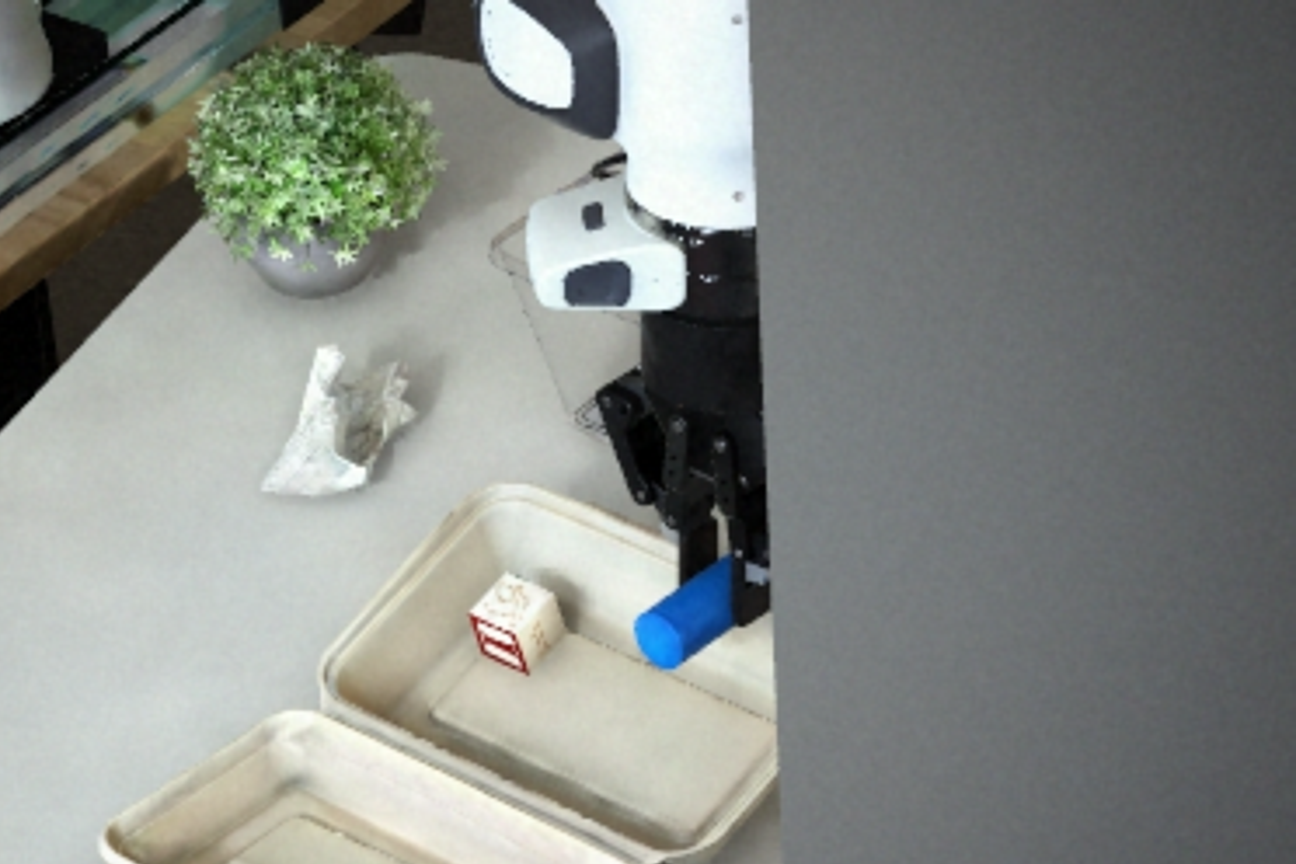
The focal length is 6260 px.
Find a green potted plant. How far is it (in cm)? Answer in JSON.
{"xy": [315, 217], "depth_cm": 326.4}
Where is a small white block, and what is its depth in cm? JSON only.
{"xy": [538, 625], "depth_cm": 296.0}
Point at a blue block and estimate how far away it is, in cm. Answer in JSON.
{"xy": [702, 614], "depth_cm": 286.3}
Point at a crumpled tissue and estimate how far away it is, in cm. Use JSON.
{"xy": [339, 437], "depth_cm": 313.5}
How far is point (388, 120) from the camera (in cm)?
325.6
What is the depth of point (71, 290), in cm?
467.6
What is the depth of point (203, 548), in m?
3.107
